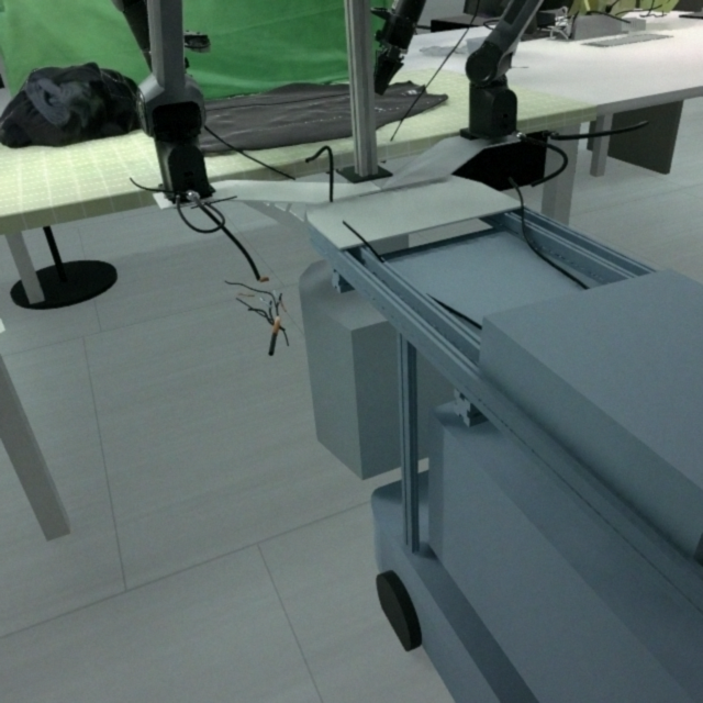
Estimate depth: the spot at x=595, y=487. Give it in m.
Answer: 0.49
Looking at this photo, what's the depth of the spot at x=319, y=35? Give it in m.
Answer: 1.79
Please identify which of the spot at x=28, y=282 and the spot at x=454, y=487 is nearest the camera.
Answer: spot at x=454, y=487
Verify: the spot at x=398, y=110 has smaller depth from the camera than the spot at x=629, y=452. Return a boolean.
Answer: false
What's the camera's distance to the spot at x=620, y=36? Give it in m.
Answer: 2.24
